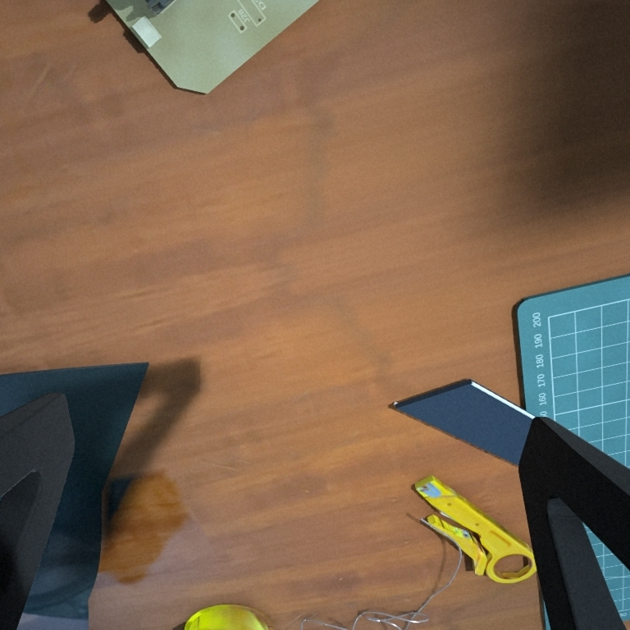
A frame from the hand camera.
Of the two, the surface at x=530, y=369 and the surface at x=458, y=546, the one nearest the camera is the surface at x=530, y=369.
Between the surface at x=102, y=410 and the surface at x=563, y=543, the one more in the foreground is the surface at x=563, y=543.
The distance between the lens and the yellow wire stripper near x=443, y=499 is 11.1 inches.
Comparing the surface at x=192, y=622 and the surface at x=594, y=386, the more distant object is the surface at x=192, y=622.
The distance from the camera to the surface at x=47, y=559 comes out to 10.7 inches.
As the crow flies, the yellow wire stripper near x=443, y=499 to the surface at x=47, y=559 is 7.1 inches.
